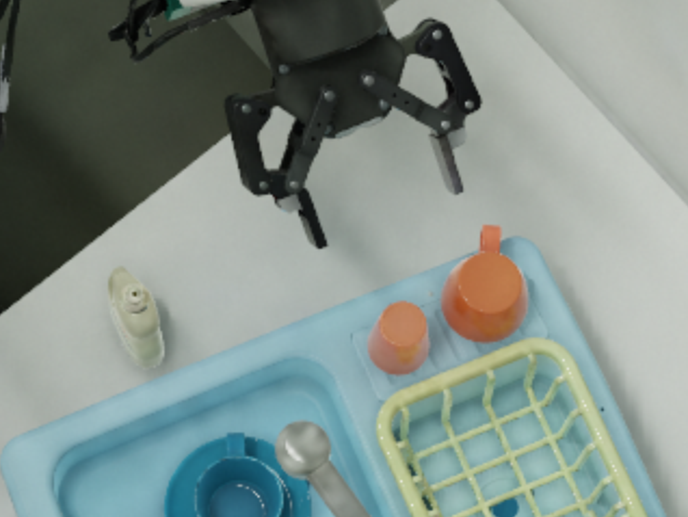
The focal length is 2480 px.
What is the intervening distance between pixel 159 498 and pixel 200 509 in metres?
0.04

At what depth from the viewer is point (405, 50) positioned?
149.3cm

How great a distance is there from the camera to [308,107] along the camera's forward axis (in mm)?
1479

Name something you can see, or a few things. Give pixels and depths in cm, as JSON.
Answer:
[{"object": "orange cup", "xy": [487, 275], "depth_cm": 161.4}, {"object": "cream soap bottle", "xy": [139, 340], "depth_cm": 168.4}, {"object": "blue cup", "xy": [241, 515], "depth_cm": 166.0}]

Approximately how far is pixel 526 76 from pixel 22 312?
0.40m

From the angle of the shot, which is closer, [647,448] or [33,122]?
[647,448]

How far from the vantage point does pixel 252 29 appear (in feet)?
8.08

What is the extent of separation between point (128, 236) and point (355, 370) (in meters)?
0.22

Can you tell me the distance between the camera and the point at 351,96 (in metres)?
1.48

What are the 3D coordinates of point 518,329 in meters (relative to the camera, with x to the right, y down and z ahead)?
(0.116, 0.047, 1.648)

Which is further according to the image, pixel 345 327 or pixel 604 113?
pixel 604 113

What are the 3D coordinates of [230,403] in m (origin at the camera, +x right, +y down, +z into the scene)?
(-0.077, 0.098, 1.683)

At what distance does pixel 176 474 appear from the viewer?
5.457ft

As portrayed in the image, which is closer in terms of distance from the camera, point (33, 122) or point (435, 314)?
point (435, 314)

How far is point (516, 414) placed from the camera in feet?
5.53

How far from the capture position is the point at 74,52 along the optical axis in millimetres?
2506

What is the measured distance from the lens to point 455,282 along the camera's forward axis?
1617mm

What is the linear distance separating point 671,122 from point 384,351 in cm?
27.5
